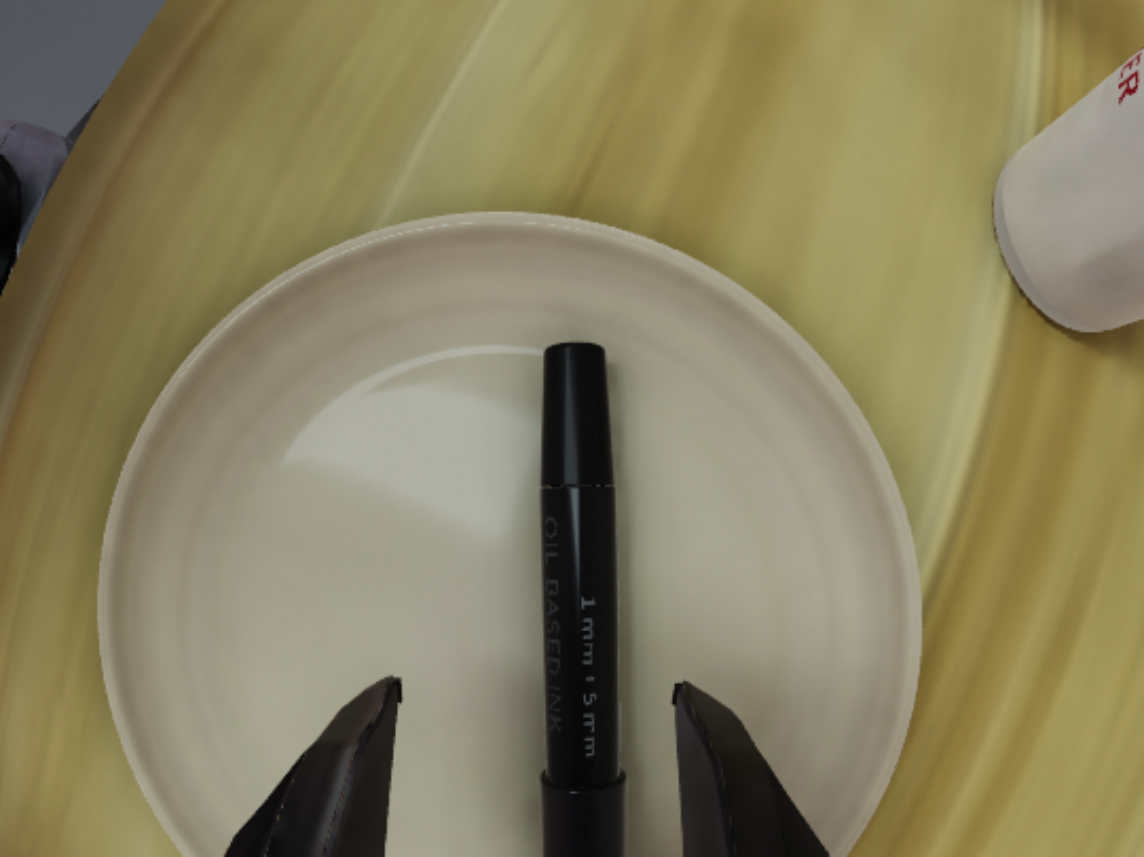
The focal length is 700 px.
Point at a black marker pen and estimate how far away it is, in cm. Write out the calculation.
Location: (591, 544)
Edge pixels: (543, 636), (619, 635)
Span in pixels = sqrt((619 - 543)^2 + (636 - 635)^2) = 76 px
Real span: about 1.6 cm
Depth = focal length * real span / span in pixels = 700 * 1.6 / 76 = 14.7 cm
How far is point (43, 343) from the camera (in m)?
0.169
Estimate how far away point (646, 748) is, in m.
0.155
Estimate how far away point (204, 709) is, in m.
0.154
